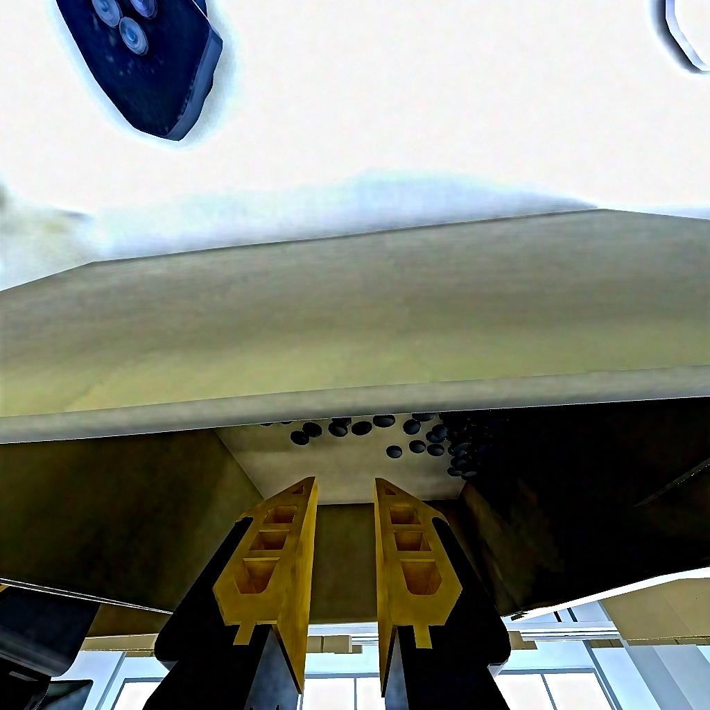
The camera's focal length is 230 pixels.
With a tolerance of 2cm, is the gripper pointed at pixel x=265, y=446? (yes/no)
no
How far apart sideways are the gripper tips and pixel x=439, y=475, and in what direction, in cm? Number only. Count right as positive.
6.9
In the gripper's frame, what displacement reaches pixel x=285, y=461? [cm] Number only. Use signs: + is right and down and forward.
(-4.3, 2.1, 3.4)
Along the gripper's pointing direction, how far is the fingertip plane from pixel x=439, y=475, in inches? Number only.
1.6
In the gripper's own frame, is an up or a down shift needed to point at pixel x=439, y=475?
down
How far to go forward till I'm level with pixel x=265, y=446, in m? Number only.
0.029
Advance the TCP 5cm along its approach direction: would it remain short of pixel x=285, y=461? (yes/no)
no
